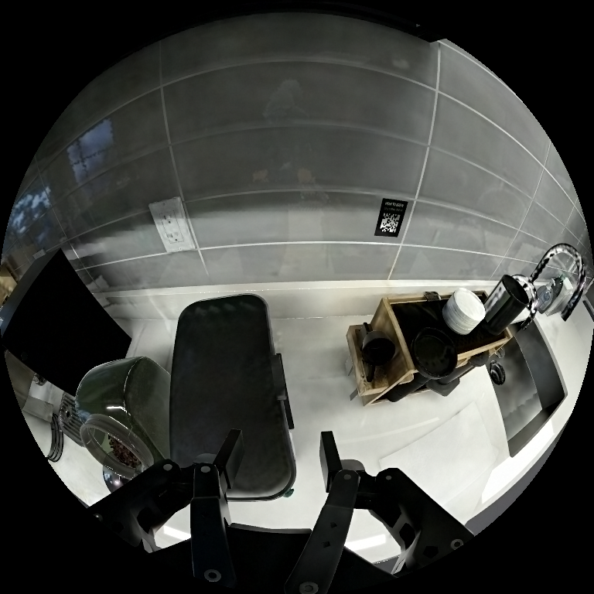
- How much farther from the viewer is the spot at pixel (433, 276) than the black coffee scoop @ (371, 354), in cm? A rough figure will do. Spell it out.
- eighteen centimetres
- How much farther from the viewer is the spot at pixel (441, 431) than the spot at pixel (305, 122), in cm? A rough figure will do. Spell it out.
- eight centimetres
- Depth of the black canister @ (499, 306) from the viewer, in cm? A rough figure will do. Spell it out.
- twenty-one centimetres
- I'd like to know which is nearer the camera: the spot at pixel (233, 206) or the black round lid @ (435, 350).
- the black round lid @ (435, 350)
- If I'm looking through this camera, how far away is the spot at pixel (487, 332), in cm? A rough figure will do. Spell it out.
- twenty-four centimetres
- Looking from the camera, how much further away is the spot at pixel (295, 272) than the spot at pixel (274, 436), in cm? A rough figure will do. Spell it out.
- twenty-seven centimetres
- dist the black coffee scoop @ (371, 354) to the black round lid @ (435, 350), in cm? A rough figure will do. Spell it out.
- nine centimetres
